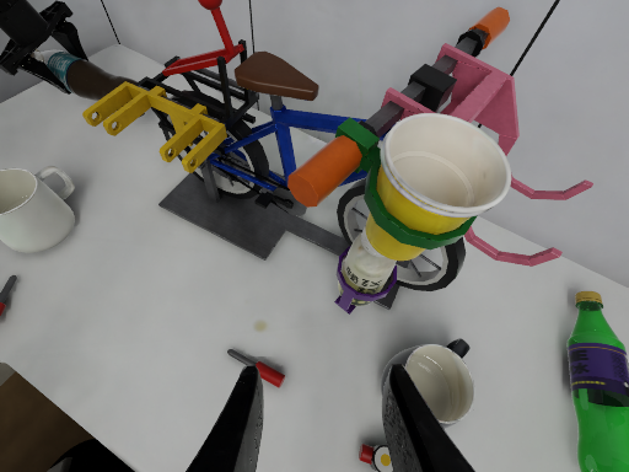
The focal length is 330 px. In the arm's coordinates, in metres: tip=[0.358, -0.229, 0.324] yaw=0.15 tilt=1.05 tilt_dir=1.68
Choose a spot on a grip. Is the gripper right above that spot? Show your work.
Grip: at (317, 176)
Where the gripper would land: (294, 424)
Error right in the image: about 0.001 m
Error up in the image: about 0.118 m
Image right, in the arm's axes = (cos(yaw), sin(yaw)) = (cos(0.15), sin(0.15)) = (0.989, 0.149)
Image up, in the arm's axes = (-sin(yaw), cos(yaw)) = (-0.149, 0.989)
Move = error right * image right + error up * image up = 0.001 * (0.989, 0.149) + 0.118 * (-0.149, 0.989) = (-0.017, 0.117) m
Target = tip + move = (0.358, -0.229) + (-0.017, 0.117) = (0.341, -0.112) m
Distance to move = sqrt((-0.017)^2 + 0.117^2) = 0.118 m
Lined up (within 0.02 m)? 0.118 >= 0.02, so no
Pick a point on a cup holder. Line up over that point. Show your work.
Cup holder: at (378, 213)
Where the gripper would land: (294, 424)
Error right in the image: about 0.040 m
Error up in the image: about 0.103 m
Image right, in the arm's axes = (cos(yaw), sin(yaw)) = (cos(0.15), sin(0.15)) = (0.989, 0.149)
Image up, in the arm's axes = (-sin(yaw), cos(yaw)) = (-0.149, 0.989)
Move = error right * image right + error up * image up = 0.040 * (0.989, 0.149) + 0.103 * (-0.149, 0.989) = (0.024, 0.108) m
Target = tip + move = (0.358, -0.229) + (0.024, 0.108) = (0.382, -0.121) m
Distance to move = sqrt(0.024^2 + 0.108^2) = 0.111 m
Lined up to begin with (within 0.02 m)? 0.111 >= 0.02, so no
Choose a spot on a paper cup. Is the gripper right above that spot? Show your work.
Paper cup: at (446, 153)
Where the gripper would land: (294, 424)
Error right in the image: about 0.088 m
Error up in the image: about 0.148 m
Image right, in the arm's axes = (cos(yaw), sin(yaw)) = (cos(0.15), sin(0.15)) = (0.989, 0.149)
Image up, in the arm's axes = (-sin(yaw), cos(yaw)) = (-0.149, 0.989)
Move = error right * image right + error up * image up = 0.088 * (0.989, 0.149) + 0.148 * (-0.149, 0.989) = (0.065, 0.159) m
Target = tip + move = (0.358, -0.229) + (0.065, 0.159) = (0.423, -0.070) m
Distance to move = sqrt(0.065^2 + 0.159^2) = 0.172 m
Lined up (within 0.02 m)? 0.172 >= 0.02, so no
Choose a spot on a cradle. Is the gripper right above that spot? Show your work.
Cradle: at (492, 103)
Where the gripper would land: (294, 424)
Error right in the image: about 0.159 m
Error up in the image: about 0.239 m
Image right, in the arm's axes = (cos(yaw), sin(yaw)) = (cos(0.15), sin(0.15)) = (0.989, 0.149)
Image up, in the arm's axes = (-sin(yaw), cos(yaw)) = (-0.149, 0.989)
Move = error right * image right + error up * image up = 0.159 * (0.989, 0.149) + 0.239 * (-0.149, 0.989) = (0.122, 0.260) m
Target = tip + move = (0.358, -0.229) + (0.122, 0.260) = (0.480, 0.031) m
Distance to move = sqrt(0.122^2 + 0.260^2) = 0.287 m
Lined up (within 0.02 m)? 0.287 >= 0.02, so no
